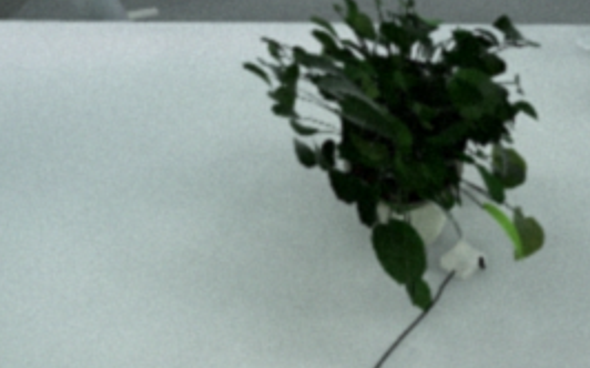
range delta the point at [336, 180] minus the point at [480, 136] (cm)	7
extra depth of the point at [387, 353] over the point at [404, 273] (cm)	9
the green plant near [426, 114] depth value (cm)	38
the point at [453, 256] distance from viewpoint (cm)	57
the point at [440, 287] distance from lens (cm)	55
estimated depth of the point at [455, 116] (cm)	42
